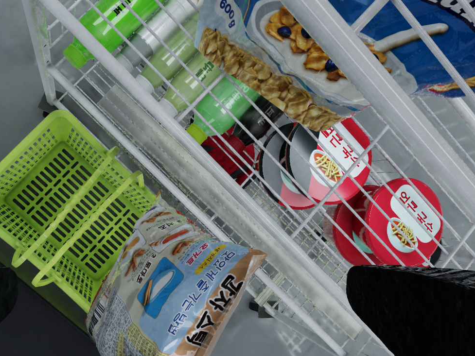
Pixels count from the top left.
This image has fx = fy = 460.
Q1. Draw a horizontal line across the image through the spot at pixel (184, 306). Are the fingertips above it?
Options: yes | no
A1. yes

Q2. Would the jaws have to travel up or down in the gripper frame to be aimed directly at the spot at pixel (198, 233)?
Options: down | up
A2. down

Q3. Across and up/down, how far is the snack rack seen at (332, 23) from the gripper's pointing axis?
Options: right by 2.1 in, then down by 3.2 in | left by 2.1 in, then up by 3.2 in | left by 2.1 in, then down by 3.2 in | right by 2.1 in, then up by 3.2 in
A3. right by 2.1 in, then up by 3.2 in

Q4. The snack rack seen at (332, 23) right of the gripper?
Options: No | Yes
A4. Yes

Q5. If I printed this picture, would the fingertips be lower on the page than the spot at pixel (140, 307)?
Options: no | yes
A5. no

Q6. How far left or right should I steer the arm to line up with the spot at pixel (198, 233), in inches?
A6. right by 0.4 in

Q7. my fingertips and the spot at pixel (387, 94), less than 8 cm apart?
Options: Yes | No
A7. No

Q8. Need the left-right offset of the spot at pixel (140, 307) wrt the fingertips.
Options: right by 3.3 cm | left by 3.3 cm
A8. left by 3.3 cm

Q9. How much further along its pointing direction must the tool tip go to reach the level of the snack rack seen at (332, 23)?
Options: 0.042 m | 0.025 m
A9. 0.025 m

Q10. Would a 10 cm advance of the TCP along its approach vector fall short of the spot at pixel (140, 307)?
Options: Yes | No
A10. Yes

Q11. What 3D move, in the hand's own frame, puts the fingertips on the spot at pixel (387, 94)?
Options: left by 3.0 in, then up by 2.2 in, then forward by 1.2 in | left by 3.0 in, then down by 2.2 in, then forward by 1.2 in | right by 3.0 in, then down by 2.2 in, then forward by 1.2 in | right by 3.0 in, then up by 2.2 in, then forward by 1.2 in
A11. right by 3.0 in, then up by 2.2 in, then forward by 1.2 in

